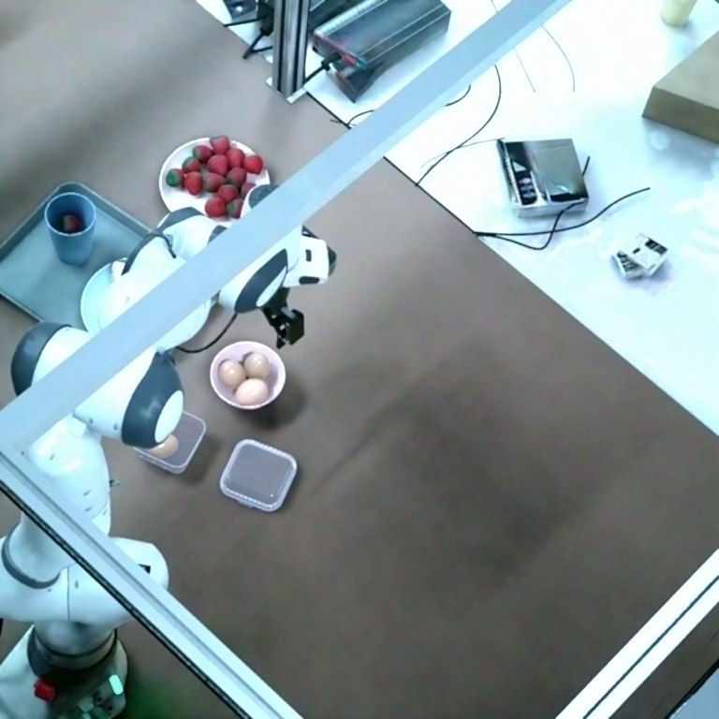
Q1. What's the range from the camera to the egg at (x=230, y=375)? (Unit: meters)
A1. about 3.14 metres

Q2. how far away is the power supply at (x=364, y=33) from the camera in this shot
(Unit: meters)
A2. about 3.48 metres

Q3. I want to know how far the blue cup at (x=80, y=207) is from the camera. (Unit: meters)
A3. about 3.22 metres

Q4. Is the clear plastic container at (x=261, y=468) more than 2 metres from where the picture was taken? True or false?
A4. true

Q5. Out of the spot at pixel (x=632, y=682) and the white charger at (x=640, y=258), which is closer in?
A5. the spot at pixel (x=632, y=682)

